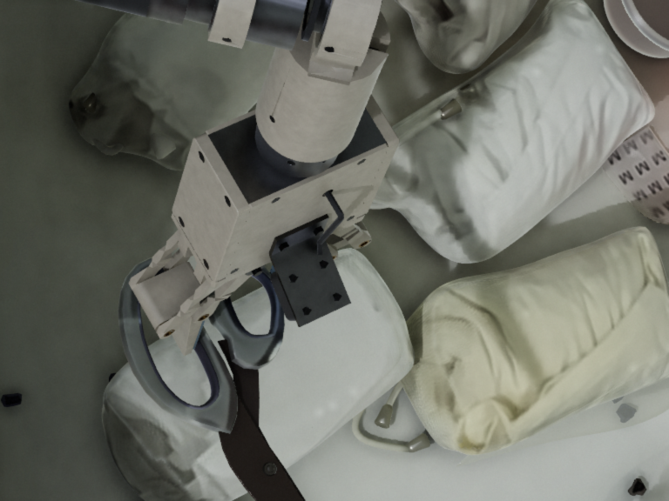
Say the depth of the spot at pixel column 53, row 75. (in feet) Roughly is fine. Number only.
5
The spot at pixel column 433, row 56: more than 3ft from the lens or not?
Yes
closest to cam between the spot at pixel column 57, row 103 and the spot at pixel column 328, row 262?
spot at pixel column 328, row 262
